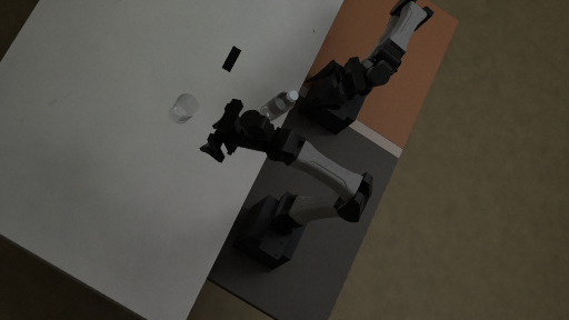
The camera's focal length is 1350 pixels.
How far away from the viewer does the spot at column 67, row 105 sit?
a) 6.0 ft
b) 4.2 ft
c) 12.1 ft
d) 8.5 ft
c
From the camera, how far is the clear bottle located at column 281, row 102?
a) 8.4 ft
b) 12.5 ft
b
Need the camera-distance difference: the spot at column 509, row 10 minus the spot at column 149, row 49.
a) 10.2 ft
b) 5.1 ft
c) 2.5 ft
b
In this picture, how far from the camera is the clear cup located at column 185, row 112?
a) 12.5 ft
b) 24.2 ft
a
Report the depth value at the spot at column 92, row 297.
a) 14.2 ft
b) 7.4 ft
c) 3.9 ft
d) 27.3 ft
a
